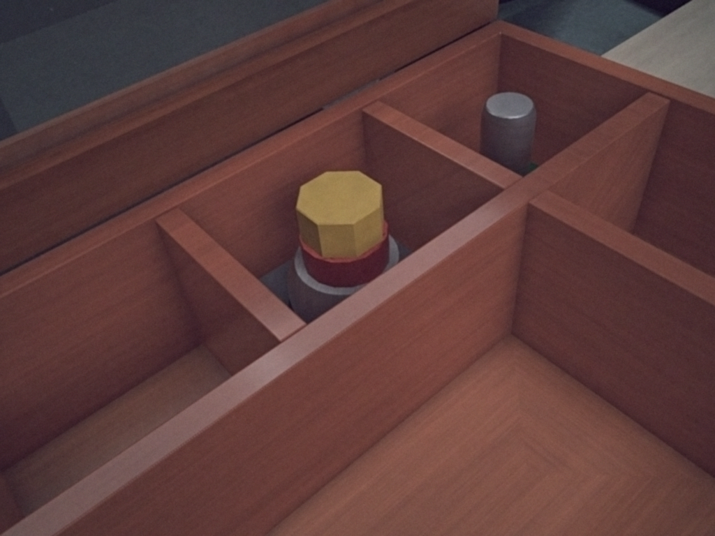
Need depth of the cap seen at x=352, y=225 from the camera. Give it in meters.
I'd say 0.151 m.
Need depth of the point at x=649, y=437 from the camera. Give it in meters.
I'd say 0.160 m.
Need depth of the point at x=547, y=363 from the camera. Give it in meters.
I'd say 0.178 m.
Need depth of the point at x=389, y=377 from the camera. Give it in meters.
I'd say 0.151 m.
